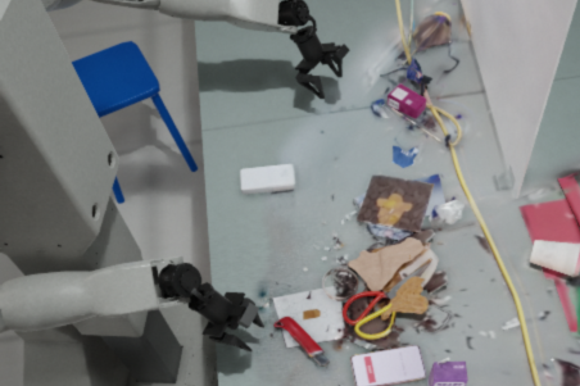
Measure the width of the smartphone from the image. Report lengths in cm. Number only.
8
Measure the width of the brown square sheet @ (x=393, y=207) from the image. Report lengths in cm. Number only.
16
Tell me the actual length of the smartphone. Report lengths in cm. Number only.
15
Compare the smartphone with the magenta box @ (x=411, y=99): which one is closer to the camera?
smartphone
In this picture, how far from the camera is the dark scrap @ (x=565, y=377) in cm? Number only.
136
